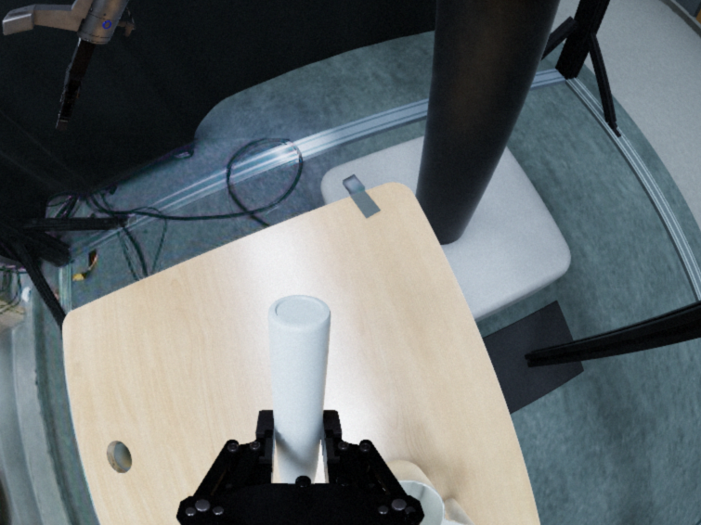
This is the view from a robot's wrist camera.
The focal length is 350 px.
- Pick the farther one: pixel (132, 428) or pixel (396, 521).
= pixel (132, 428)
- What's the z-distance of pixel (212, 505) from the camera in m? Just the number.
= 0.098
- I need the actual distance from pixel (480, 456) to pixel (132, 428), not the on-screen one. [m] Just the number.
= 0.445
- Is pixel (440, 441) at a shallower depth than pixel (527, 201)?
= Yes.
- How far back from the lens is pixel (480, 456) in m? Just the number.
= 0.338
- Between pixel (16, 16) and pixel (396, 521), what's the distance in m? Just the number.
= 0.608
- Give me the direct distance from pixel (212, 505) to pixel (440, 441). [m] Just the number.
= 0.314
